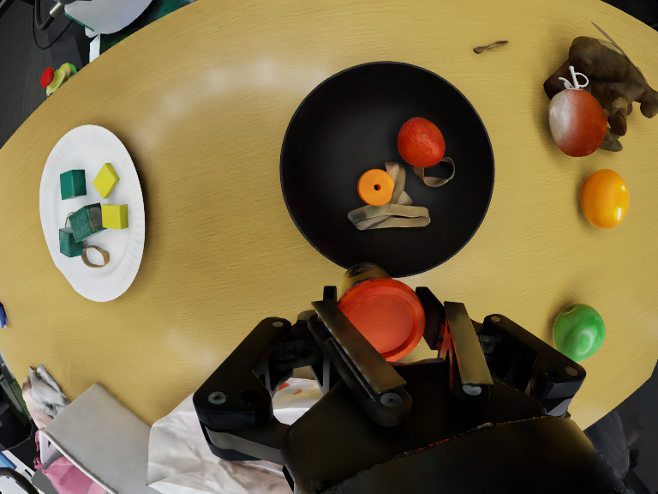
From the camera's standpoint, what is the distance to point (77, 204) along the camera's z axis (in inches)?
10.53

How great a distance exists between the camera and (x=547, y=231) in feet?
0.904

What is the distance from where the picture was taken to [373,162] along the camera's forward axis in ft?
0.848

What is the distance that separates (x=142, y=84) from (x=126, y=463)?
0.530 meters

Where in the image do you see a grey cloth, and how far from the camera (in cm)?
[50, 393], 33.1 cm

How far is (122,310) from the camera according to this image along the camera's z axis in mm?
304

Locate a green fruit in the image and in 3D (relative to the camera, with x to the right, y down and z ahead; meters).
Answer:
[586, 336], at (0.321, 0.112, 0.235)

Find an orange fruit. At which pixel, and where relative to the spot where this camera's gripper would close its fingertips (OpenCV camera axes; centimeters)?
(607, 205), offset (30.1, -8.2, 4.5)

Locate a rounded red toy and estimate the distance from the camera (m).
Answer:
(589,129), 0.182 m

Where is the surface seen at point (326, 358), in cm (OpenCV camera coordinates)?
(-0.1, 4.1, 9.8)

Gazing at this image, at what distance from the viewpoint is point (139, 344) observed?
0.315 meters

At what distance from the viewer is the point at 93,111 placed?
0.242 metres

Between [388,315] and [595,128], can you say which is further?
[595,128]

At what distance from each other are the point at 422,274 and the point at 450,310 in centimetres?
18.5

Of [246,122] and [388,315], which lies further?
[246,122]

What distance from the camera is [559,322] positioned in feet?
0.921

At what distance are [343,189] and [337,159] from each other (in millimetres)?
29

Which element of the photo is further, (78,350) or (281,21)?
(78,350)

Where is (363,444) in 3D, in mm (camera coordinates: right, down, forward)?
(9, 49, 58)

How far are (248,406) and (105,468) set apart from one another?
44.5cm

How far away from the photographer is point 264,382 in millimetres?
95

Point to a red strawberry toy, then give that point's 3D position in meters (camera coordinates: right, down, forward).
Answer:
(430, 144), at (0.083, -0.083, 0.209)
